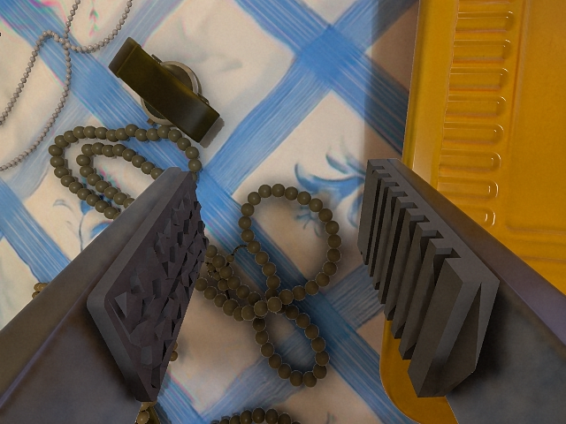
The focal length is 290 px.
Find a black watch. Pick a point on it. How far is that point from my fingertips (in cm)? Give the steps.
Where the fingertips would meet: pixel (284, 208), depth ≈ 7.0 cm
Black watch: pixel (174, 102), depth ≈ 16.0 cm
Forward = object depth - fingertip depth = 16.0 - 7.0 = 9.0 cm
Right of the fingertips ≈ -6.1 cm
Down from the fingertips ≈ -6.1 cm
Straight-line distance = √(forward² + right² + down²) = √(9.0² + (-6.1)² + (-6.1)²) = 12.5 cm
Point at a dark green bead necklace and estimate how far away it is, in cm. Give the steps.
Location: (302, 321)
Edges: (250, 320), (339, 235)
Size in pixels = √((339 - 250)² + (320 - 235)²) = 123 px
Actual size ≈ 7.2 cm
Depth = focal length × actual size / size in pixels = 290 × 7.2 / 123 = 17.0 cm
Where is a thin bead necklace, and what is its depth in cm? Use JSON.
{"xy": [19, 157], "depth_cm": 20.8}
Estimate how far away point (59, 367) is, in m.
0.028
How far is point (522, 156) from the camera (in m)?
0.151
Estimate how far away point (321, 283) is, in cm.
16.6
